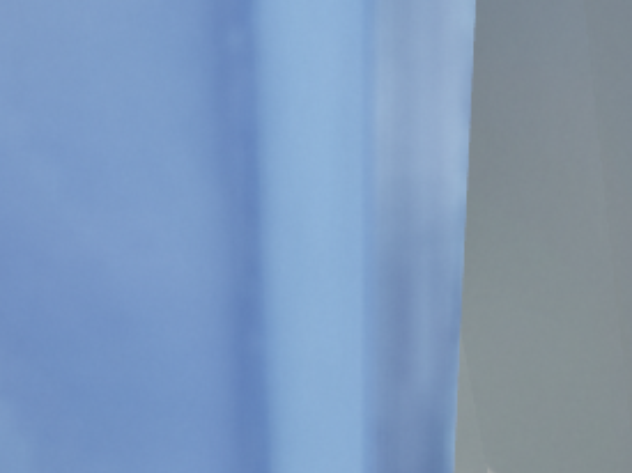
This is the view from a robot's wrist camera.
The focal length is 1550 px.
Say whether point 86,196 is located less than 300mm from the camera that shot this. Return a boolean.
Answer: true
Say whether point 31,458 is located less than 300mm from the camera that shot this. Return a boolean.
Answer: true
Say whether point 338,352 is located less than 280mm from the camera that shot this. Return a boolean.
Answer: true
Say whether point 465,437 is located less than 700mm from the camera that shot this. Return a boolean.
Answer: true
